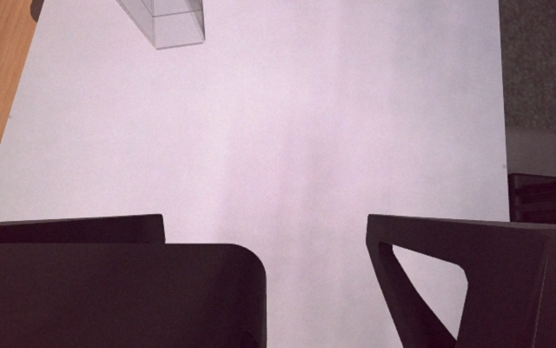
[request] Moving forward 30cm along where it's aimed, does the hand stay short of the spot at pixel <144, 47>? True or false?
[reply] false
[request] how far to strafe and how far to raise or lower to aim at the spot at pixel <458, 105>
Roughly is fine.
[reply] 18cm right / 5cm up
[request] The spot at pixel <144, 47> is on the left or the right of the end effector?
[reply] left
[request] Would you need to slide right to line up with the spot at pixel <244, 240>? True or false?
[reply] false
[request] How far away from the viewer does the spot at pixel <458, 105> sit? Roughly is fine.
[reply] 27cm
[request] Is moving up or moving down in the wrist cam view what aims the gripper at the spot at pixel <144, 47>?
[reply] up
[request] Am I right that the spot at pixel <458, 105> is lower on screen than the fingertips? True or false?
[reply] false
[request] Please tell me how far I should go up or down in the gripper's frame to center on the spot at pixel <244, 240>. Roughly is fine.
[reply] 7cm down
